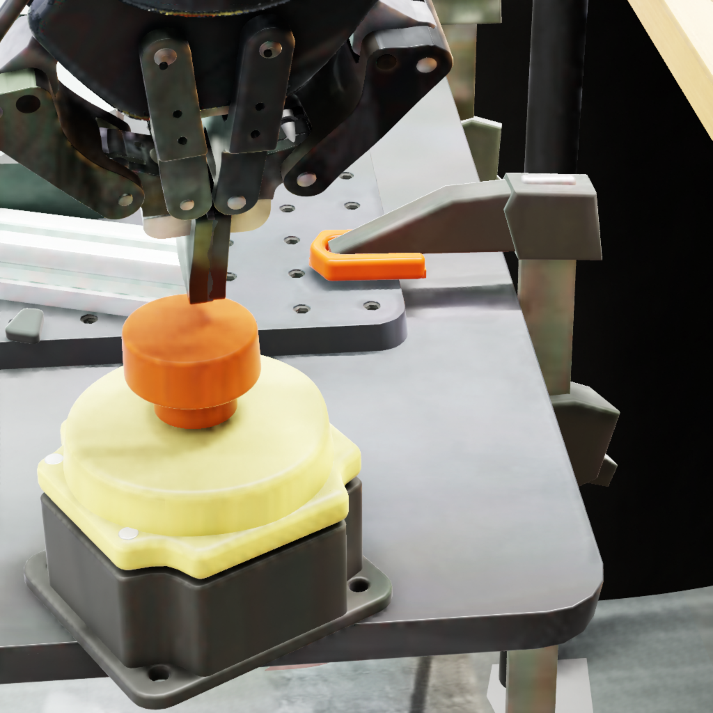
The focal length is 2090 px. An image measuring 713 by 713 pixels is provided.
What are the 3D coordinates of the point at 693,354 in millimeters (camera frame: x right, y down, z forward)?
(293, -2, 1815)

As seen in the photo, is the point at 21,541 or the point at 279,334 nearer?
the point at 21,541

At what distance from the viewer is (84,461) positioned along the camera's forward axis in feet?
1.928

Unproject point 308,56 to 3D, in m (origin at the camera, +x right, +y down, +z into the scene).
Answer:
(-0.012, -0.075, 0.520)

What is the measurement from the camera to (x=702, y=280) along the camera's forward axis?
1.776 meters

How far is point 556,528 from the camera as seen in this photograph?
665mm

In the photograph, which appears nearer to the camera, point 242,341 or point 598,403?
point 242,341

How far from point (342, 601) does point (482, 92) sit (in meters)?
1.075

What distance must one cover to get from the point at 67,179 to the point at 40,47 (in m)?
0.039

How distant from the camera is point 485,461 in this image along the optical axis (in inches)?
27.38

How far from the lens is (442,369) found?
743 millimetres

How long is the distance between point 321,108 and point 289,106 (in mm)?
16

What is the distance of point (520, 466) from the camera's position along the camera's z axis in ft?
2.275

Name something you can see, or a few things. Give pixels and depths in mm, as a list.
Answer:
- stop button box [218,436]: 596 mm

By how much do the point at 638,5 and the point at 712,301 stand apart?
0.783m

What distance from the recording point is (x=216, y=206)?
1.822 ft

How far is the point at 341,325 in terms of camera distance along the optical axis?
2.447 feet

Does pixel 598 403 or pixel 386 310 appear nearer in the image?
pixel 386 310
